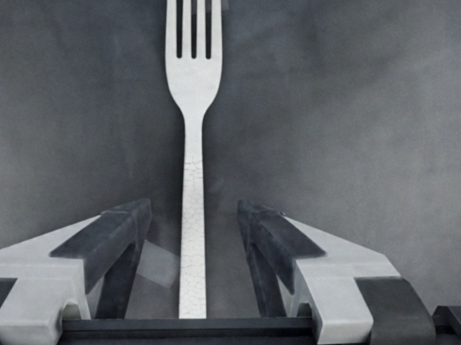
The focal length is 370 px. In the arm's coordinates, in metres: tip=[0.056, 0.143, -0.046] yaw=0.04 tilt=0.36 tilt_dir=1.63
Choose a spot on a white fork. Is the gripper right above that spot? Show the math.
White fork: pixel (196, 97)
Where the gripper would land: (194, 196)
Offset right in the picture ≈ 0.001 m
Offset up in the picture ≈ 0.047 m
Picture right, in the arm's axes = (cos(yaw), sin(yaw)) = (cos(0.04), sin(0.04)) = (0.999, 0.040)
Picture up, in the arm's axes = (-sin(yaw), cos(yaw)) = (-0.040, 0.999)
Move = offset right * picture right + offset up * picture up = 0.001 * (0.999, 0.040) + 0.047 * (-0.040, 0.999) = (-0.001, 0.047) m
Goal = tip + move = (0.056, 0.143) + (-0.001, 0.047) = (0.055, 0.190) m
Length of the move = sqrt((-0.001)^2 + 0.047^2) = 0.047 m
Lined up (within 0.02 m)? 0.047 >= 0.02, so no
